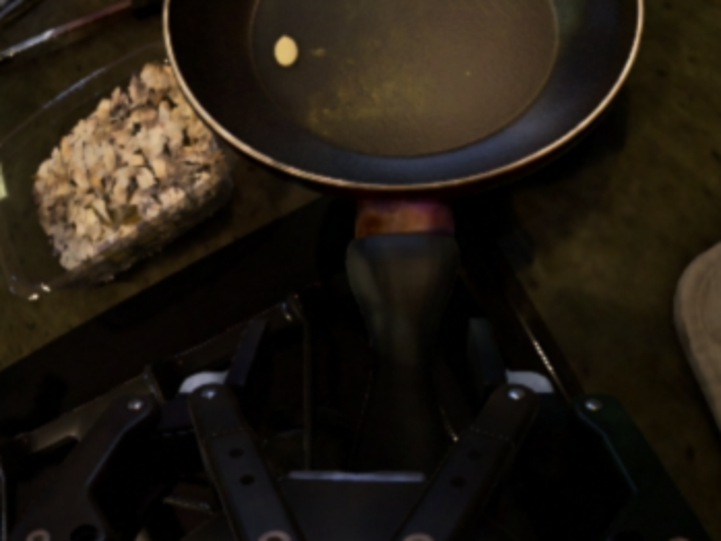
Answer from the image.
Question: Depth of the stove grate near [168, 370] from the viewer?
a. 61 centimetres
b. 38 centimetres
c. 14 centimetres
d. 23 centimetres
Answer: b.

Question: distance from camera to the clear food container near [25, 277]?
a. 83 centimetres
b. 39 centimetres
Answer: b.

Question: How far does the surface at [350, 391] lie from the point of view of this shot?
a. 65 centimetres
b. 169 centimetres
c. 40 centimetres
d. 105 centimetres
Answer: c.

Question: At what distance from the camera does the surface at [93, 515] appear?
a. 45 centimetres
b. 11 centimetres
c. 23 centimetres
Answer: b.

